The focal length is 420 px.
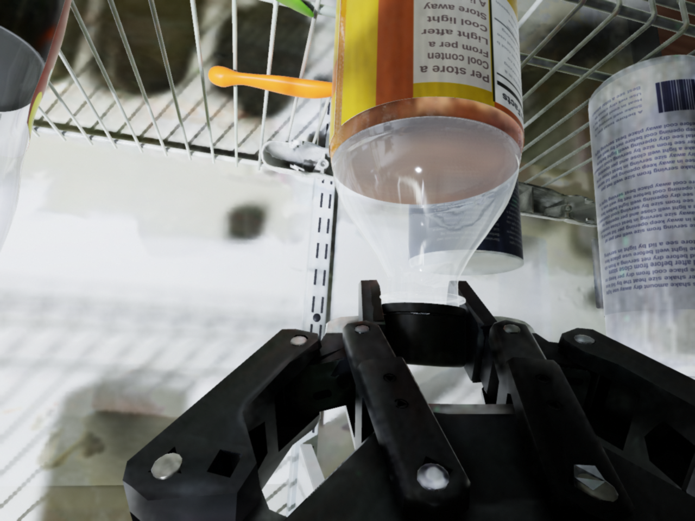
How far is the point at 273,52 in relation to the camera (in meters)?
0.56

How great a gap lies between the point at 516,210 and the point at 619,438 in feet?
0.69

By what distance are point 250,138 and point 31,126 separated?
33.4cm

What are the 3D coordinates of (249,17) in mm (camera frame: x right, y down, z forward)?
(-130, -322, 559)

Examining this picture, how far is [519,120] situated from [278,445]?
122 mm

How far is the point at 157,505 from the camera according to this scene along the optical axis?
71 millimetres

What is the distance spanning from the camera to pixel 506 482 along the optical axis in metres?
0.07

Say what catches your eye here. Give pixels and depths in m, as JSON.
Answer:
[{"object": "bottle", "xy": [456, 106], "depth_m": 0.124}, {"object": "orange utensil", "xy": [308, 86], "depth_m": 0.316}]

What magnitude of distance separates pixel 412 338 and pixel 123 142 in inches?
17.24

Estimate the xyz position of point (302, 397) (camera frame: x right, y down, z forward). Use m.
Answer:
(-0.013, 0.038, 0.117)

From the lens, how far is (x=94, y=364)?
1.396 feet

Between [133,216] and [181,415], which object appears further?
[133,216]

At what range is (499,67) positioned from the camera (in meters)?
0.13

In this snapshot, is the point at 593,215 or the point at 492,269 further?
the point at 593,215

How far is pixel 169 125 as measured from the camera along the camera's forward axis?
19.78 inches

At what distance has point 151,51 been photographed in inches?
20.37

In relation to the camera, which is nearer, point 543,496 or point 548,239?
point 543,496

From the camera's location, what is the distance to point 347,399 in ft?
0.40
